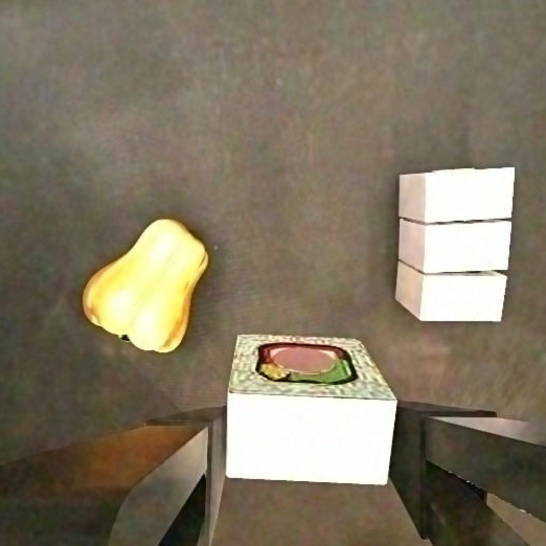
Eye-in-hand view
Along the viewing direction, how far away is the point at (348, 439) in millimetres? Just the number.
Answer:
91
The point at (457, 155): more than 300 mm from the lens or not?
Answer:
no
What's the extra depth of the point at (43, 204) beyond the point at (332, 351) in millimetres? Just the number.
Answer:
98
